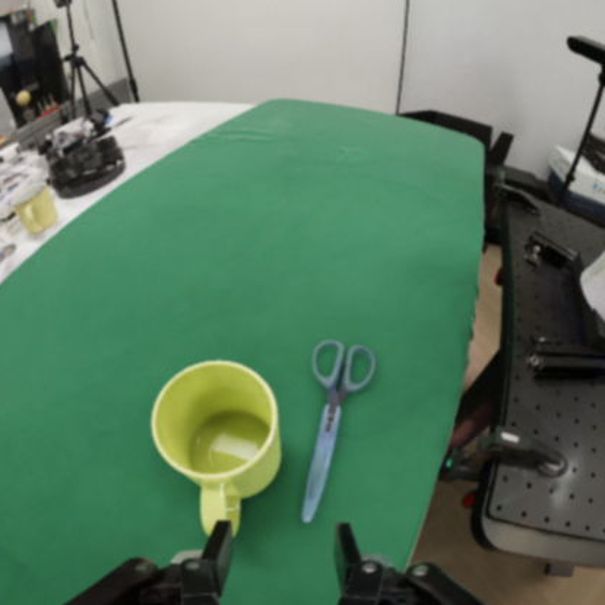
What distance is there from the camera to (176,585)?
86mm

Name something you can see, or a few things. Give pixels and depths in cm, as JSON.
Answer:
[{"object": "blue scissors", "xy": [349, 387], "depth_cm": 31.9}, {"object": "yellow cup", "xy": [212, 428], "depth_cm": 28.8}, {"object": "black strap", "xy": [67, 193], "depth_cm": 63.9}, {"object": "black coiled band", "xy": [100, 146], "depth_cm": 63.0}, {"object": "yellow mug", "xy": [27, 202], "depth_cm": 50.0}]

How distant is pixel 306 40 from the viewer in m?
1.371

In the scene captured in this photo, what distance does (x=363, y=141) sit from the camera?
746 millimetres

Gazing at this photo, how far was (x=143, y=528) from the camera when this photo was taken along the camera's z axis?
0.220 meters

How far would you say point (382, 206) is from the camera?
546 mm

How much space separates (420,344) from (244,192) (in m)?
0.396

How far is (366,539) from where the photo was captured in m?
0.229

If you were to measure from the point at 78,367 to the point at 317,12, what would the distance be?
5.858 feet

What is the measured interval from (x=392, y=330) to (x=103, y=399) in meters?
0.320

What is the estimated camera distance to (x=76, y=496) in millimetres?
221

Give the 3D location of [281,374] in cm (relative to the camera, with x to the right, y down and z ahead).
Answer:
(-2.1, 7.2, 33.5)

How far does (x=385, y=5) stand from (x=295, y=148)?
1211mm

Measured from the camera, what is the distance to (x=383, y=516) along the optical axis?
0.796ft

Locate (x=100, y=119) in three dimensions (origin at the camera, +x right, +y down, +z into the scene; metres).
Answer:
(-0.684, -0.633, 0.905)

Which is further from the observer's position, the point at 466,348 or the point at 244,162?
the point at 244,162

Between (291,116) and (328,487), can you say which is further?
(291,116)

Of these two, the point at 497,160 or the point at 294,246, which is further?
the point at 497,160
